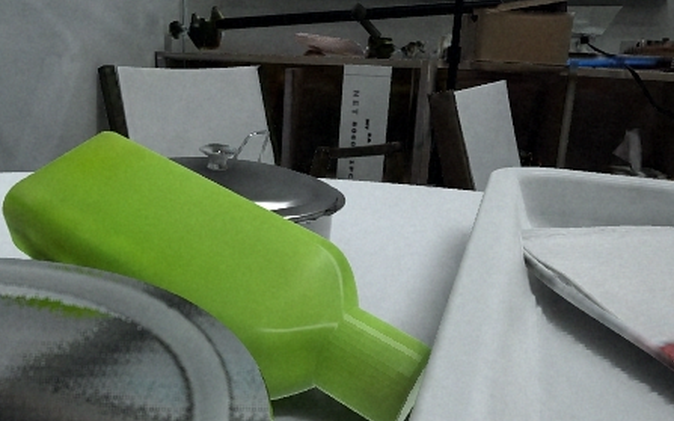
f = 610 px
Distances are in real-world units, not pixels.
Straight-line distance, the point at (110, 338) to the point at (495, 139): 4.1 feet.
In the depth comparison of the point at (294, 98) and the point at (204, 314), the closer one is the point at (204, 314).
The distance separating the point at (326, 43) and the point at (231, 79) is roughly 1.0 feet.
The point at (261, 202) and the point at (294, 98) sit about 4.9 feet from each other.
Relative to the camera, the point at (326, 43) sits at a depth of 5.3 feet.
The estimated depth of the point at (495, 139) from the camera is 4.2 feet.
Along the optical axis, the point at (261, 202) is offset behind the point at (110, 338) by 0.4 feet.
